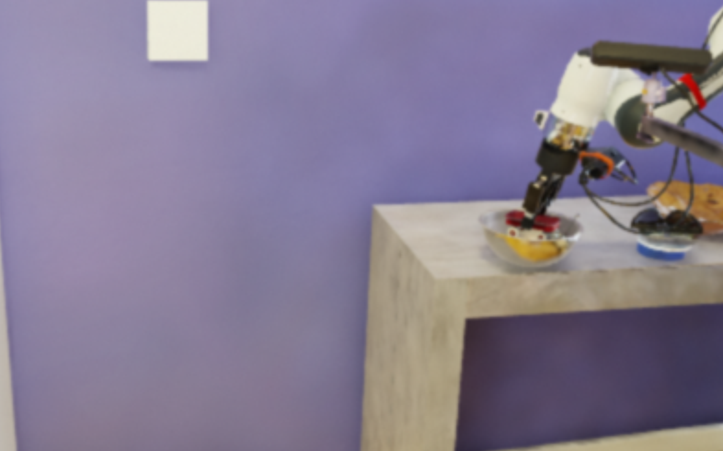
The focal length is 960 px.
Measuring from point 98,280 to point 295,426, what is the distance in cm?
60.6

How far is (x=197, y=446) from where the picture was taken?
88.98 inches

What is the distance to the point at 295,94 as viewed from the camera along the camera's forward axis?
2047 millimetres

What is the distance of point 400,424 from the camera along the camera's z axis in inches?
80.50

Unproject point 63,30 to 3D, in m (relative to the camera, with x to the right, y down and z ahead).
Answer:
(-0.592, -0.387, 1.870)

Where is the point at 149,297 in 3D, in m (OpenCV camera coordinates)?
(-0.469, 0.159, 2.104)

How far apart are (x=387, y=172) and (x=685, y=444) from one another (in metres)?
1.193

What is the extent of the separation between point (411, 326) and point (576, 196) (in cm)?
63.2

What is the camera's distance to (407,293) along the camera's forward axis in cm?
195.2

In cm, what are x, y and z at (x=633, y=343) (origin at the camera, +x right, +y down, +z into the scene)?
(70.1, 30.4, 251.8)

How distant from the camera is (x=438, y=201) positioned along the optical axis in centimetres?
222.7

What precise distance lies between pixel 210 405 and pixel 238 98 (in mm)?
730

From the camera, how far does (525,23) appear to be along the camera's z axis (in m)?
2.142

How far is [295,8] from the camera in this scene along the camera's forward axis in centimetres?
198.6

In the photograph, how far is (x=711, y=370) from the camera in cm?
262.1

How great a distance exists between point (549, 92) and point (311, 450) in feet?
3.363

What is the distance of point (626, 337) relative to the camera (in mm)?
2506
